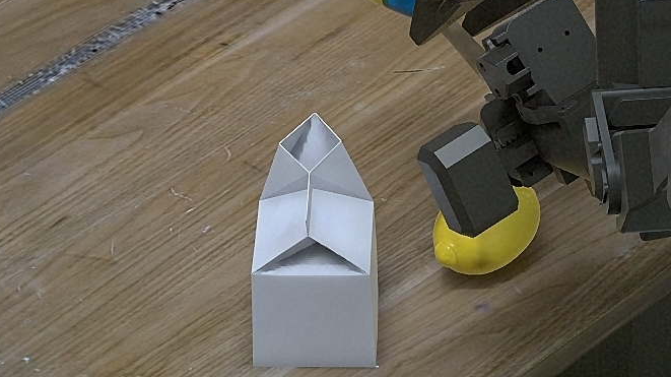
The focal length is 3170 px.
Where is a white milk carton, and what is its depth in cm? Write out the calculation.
Pixel: (291, 261)
Endpoints: (312, 113), (315, 366)
Span in pixels = sqrt((315 - 312)^2 + (366 - 113)^2) = 253 px
Real span: about 16.1 cm
Depth = focal length * real span / span in pixels = 3170 * 16.1 / 253 = 201.7 cm
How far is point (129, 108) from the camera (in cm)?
226.2
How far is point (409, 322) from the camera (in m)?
2.053
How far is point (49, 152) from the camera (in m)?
2.217
